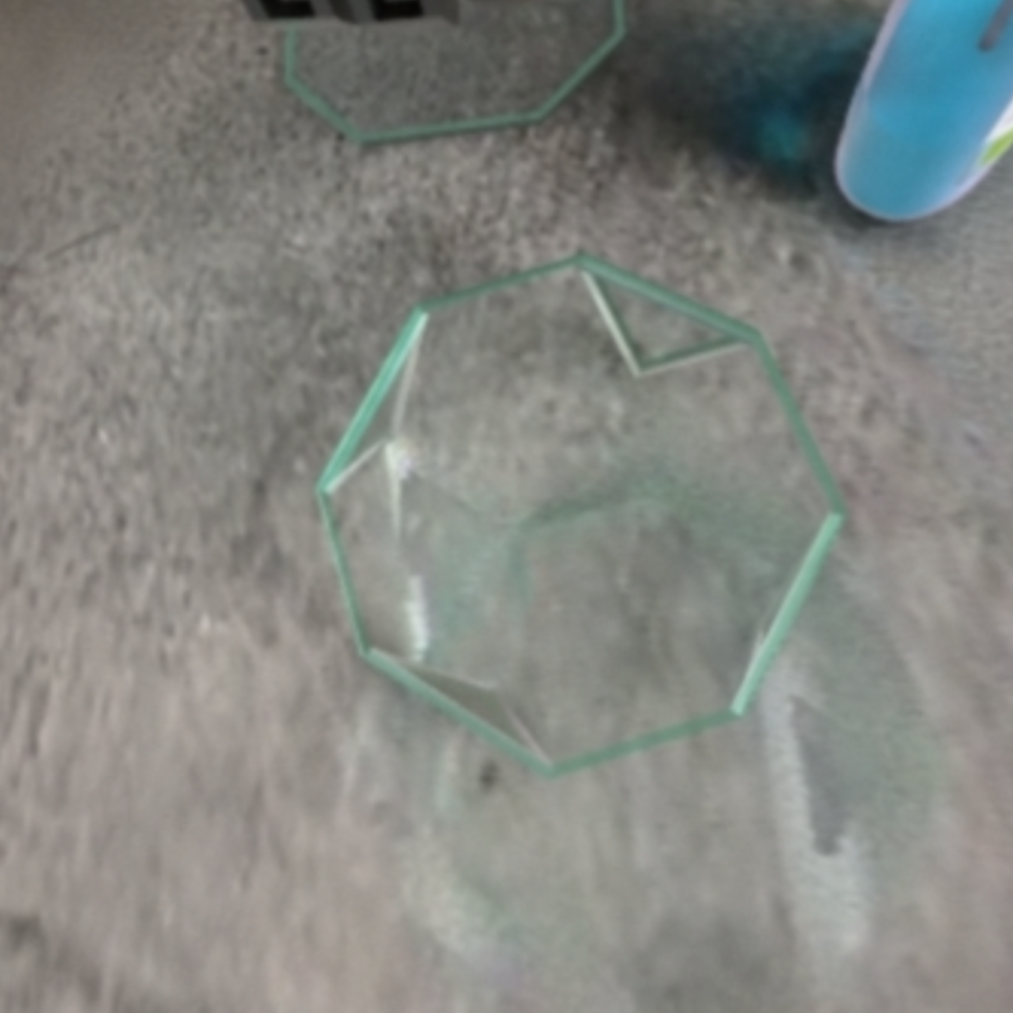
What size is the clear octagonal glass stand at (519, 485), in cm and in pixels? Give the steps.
Real size ≈ 14.8 cm
Endpoints: (362, 403), (790, 626)
Size in pixels = √((790 - 362)² + (626 - 403)²) = 483 px
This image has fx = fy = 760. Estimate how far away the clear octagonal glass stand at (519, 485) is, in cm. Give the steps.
Distance from the camera = focal length · real size / size in pixels = 760 · 14.8 / 483 = 23.3 cm
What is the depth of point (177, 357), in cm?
31.2
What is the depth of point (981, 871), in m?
0.22
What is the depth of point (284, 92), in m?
0.33
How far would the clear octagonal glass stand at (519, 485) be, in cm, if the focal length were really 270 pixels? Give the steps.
Distance from the camera = focal length · real size / size in pixels = 270 · 14.8 / 483 = 8.3 cm
